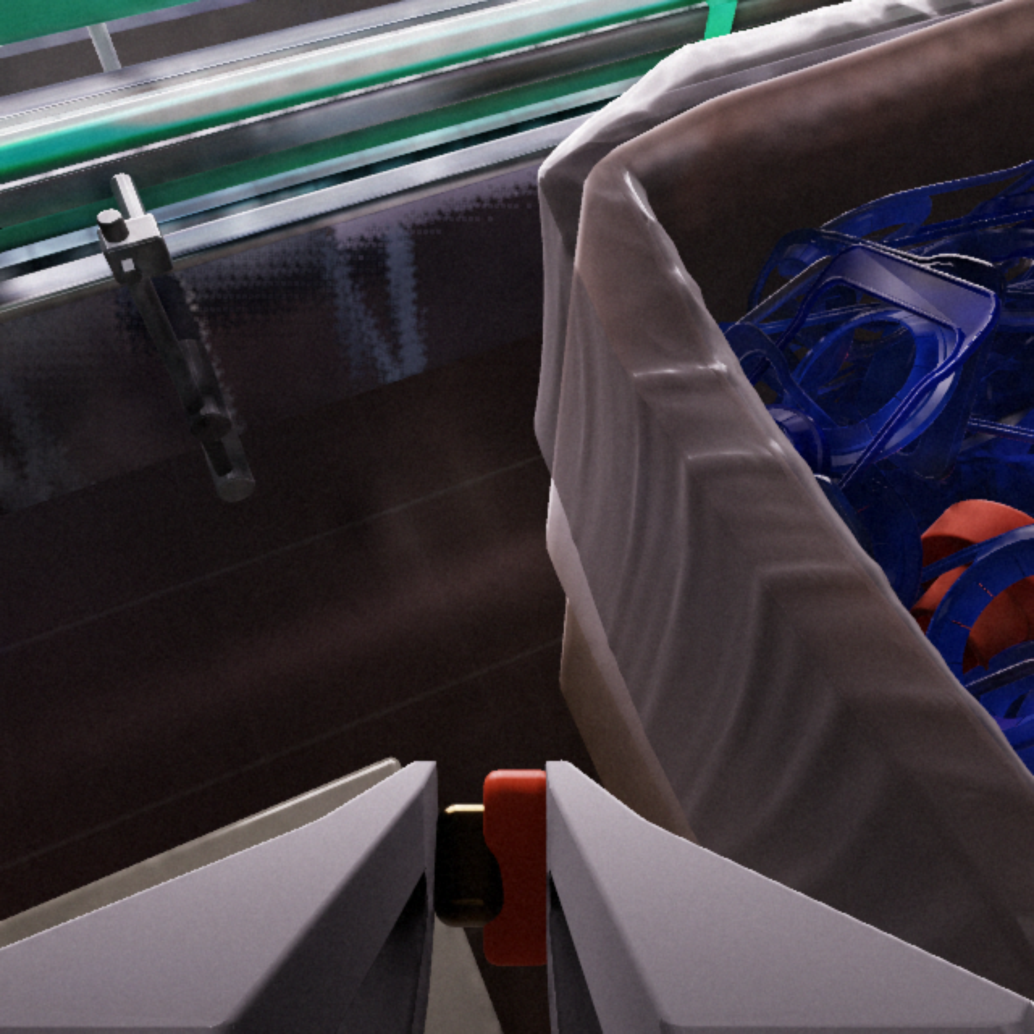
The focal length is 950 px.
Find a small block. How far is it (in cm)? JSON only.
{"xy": [490, 836], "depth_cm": 11.3}
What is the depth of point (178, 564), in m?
1.395
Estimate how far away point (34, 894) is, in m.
1.144
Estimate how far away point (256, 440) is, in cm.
152.1
